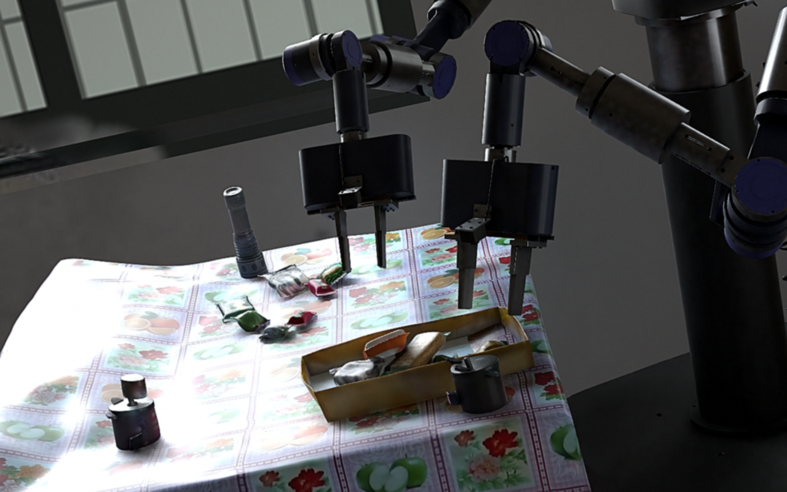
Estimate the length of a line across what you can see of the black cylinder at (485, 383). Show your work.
Physical size ~ 6.2 cm
Edge pixels: (455, 386), (503, 382)
Size in the image = sqrt((503 - 455)**2 + (386 - 382)**2) = 48 px
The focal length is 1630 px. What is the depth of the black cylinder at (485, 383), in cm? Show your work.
Distance from the camera = focal length * physical size / size in the image = 1630 * 6.2 / 48 = 210.5 cm
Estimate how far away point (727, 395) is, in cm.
264.1
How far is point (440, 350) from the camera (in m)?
2.32
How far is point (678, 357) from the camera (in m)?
2.99
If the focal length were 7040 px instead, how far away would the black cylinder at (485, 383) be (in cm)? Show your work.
Distance from the camera = focal length * physical size / size in the image = 7040 * 6.2 / 48 = 909.3 cm
